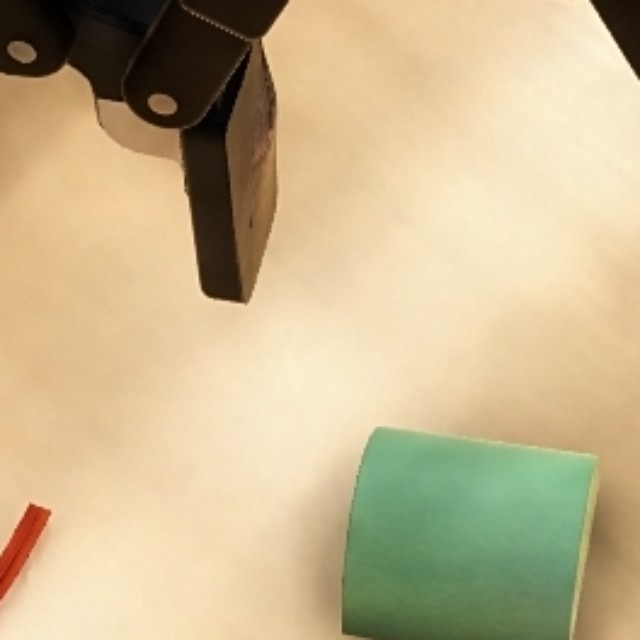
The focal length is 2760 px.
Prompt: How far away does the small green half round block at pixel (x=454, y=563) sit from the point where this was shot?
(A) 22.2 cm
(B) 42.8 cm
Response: (B)

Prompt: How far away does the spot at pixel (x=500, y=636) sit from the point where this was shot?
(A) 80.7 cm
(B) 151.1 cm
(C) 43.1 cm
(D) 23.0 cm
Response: (C)

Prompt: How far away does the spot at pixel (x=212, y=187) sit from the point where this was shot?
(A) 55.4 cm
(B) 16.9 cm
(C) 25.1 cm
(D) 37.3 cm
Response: (D)

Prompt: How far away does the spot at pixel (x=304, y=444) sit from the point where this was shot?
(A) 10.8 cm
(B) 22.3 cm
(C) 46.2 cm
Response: (C)

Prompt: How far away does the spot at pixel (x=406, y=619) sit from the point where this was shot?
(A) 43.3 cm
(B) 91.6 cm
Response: (A)

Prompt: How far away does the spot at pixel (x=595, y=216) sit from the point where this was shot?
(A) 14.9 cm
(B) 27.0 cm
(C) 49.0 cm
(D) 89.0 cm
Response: (C)

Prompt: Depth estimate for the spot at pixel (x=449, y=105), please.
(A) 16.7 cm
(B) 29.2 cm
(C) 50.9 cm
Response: (C)

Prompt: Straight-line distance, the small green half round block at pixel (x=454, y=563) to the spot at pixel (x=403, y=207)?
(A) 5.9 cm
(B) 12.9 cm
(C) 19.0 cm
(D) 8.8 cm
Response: (D)

